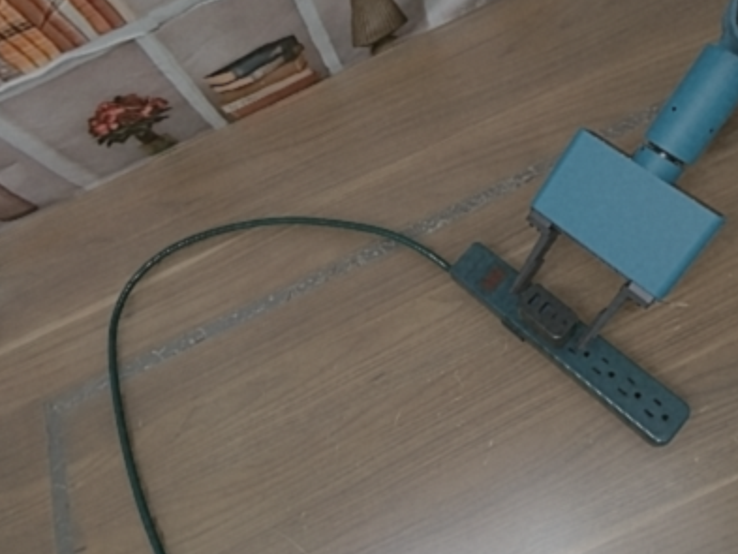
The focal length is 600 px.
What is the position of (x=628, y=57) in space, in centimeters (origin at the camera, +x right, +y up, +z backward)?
(32.0, 27.1, -67.8)

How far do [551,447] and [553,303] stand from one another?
14.2 centimetres

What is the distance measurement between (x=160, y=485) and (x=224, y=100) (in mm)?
457

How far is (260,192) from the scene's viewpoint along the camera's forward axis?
76.5 centimetres

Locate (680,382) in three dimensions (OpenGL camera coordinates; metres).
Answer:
(0.300, -0.099, -0.547)

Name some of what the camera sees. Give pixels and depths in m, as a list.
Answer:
- black power adapter (560,322): 0.525 m
- blue-teal power strip (641,400): 0.522 m

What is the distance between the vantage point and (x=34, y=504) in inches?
27.82

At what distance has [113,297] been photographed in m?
0.77

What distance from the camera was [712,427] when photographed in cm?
52.7

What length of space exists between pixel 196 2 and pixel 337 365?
0.42m

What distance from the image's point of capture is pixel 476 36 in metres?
0.75

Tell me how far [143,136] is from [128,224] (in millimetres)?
115

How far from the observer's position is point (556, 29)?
0.72 meters

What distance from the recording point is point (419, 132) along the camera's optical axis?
728mm

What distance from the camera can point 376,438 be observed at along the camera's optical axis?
2.028 feet
